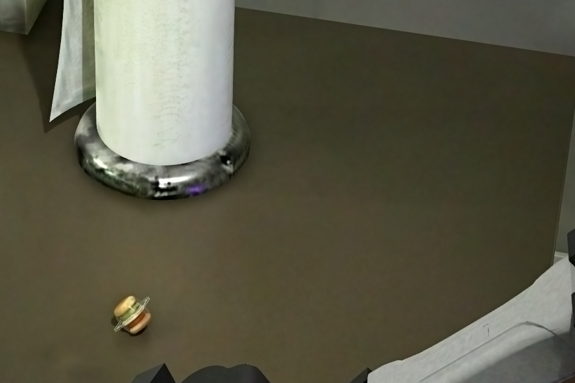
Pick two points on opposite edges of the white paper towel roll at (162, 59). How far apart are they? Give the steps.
Physical size ≈ 17.6 cm
Opposite edges: (59, 57), (233, 62)
Size in pixels = √((233 - 59)² + (62 - 57)²) = 174 px
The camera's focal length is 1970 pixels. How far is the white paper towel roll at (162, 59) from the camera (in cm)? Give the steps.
Depth = focal length × physical size / size in pixels = 1970 × 17.6 / 174 = 199.3 cm
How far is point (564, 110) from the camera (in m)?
2.06
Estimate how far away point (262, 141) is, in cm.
200.8
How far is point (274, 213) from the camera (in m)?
1.92
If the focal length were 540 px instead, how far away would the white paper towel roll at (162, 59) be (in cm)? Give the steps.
Depth = focal length × physical size / size in pixels = 540 × 17.6 / 174 = 54.6 cm
